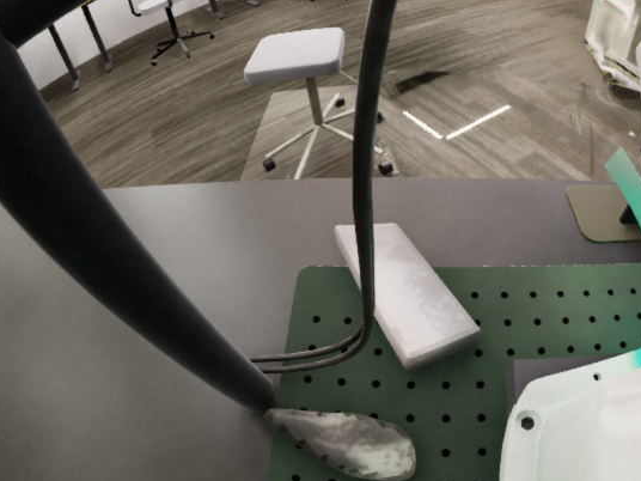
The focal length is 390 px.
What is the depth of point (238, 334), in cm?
31.1
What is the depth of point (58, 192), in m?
0.088
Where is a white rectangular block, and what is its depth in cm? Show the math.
Position in the image: (422, 298)
Endpoints: (377, 320), (436, 274)
Size in pixels = √((436 - 377)² + (320 - 274)²) = 75 px
Physical size ≈ 5.6 cm
Distance from the camera = focal length · physical size / size in pixels = 390 · 5.6 / 75 = 29.1 cm
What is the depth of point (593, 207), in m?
0.370
